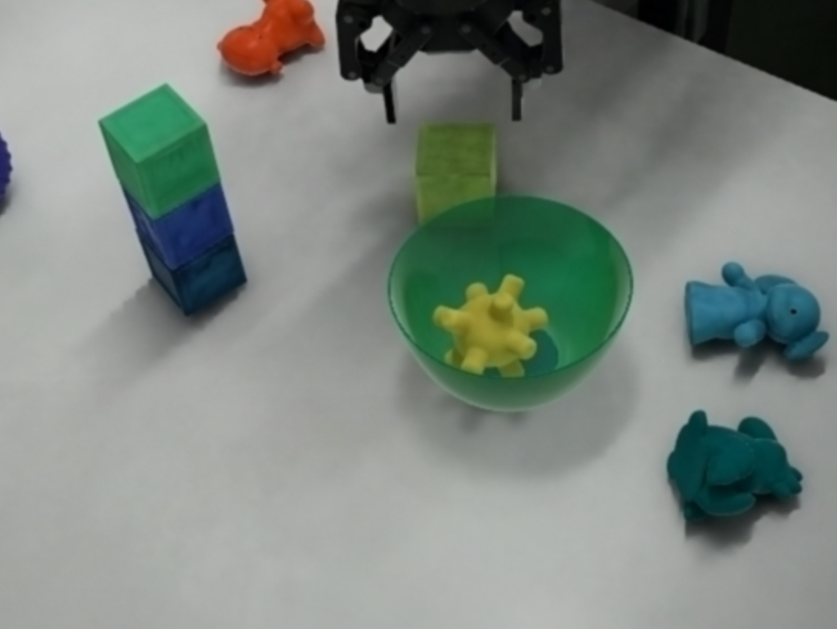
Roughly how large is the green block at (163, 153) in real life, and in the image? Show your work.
Real size ≈ 7.5 cm
Edge pixels: (133, 100), (189, 199)
Size in the image = √((189 - 133)² + (199 - 100)²) = 114 px
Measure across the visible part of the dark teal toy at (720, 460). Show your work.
Real size ≈ 6.6 cm
Edge pixels: (668, 476), (778, 443)
Size in the image = √((778 - 668)² + (476 - 443)²) = 115 px
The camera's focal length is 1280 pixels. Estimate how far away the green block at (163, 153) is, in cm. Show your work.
Depth = focal length · real size / size in the image = 1280 · 7.5 / 114 = 84.2 cm
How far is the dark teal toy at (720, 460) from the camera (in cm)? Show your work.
Depth = focal length · real size / size in the image = 1280 · 6.6 / 115 = 73.5 cm
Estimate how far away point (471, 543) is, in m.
0.79
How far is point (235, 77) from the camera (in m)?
1.09
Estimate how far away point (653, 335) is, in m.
0.86
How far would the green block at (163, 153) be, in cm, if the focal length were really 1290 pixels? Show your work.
Depth = focal length · real size / size in the image = 1290 · 7.5 / 114 = 84.9 cm
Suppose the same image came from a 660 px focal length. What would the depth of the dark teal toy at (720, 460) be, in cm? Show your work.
Depth = focal length · real size / size in the image = 660 · 6.6 / 115 = 37.9 cm
